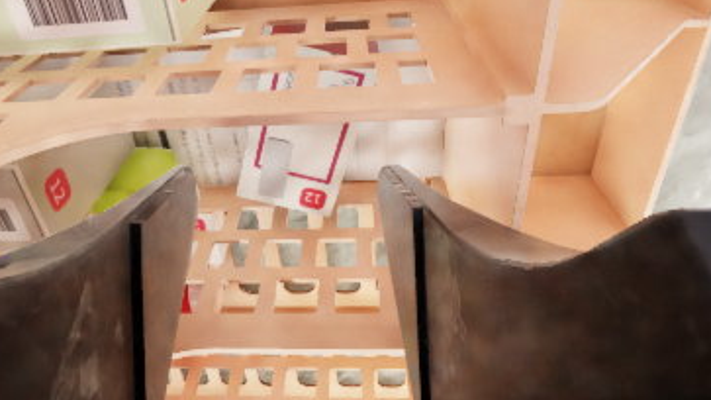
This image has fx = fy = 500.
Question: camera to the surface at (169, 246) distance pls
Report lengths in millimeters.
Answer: 120

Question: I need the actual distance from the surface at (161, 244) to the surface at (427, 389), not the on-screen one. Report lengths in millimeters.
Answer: 68

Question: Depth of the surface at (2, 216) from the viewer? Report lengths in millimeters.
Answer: 144

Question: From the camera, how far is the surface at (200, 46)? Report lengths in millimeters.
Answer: 146

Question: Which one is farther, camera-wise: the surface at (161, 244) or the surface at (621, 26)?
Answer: surface at (621, 26)

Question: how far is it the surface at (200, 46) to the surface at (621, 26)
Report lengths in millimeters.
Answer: 121

